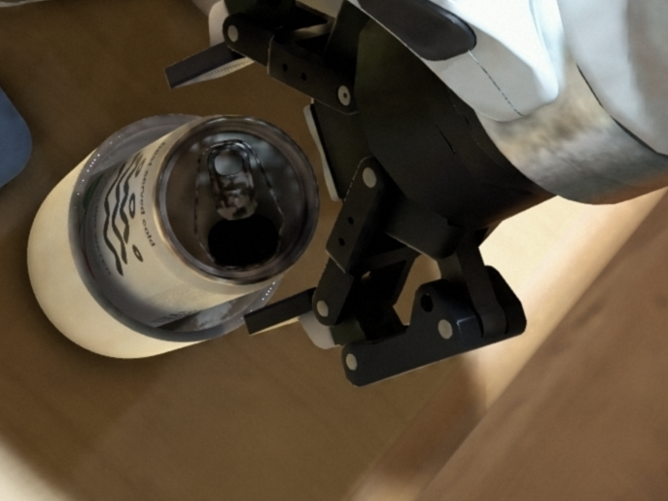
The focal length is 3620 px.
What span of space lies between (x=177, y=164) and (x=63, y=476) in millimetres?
175

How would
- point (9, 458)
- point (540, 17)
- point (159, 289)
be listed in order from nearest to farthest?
point (540, 17) → point (159, 289) → point (9, 458)

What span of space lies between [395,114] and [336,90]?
5.1cm

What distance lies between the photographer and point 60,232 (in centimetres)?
121.5

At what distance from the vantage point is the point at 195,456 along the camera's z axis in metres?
1.289

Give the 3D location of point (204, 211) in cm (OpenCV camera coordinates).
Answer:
(-4.1, -1.2, 114.3)

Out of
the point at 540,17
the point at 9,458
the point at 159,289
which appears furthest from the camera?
the point at 9,458

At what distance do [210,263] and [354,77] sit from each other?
103 mm

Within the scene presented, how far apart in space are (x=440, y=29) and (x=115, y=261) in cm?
25.5

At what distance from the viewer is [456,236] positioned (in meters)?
1.061

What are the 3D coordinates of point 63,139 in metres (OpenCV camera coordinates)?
(-0.096, -0.039, 1.290)

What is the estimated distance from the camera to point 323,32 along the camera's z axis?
3.607ft

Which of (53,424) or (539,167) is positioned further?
(53,424)

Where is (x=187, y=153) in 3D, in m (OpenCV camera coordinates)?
(-0.046, -0.031, 1.144)

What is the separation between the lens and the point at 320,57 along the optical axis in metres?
1.080

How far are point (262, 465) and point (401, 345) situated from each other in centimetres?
22.5

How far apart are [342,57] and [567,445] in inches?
43.29

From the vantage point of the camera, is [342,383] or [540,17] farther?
[342,383]

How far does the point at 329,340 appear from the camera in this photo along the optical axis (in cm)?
111.6

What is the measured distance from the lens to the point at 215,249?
1.143 metres

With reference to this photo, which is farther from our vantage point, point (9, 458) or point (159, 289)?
point (9, 458)

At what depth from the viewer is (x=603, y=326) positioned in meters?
2.170

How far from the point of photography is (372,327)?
1.104 meters
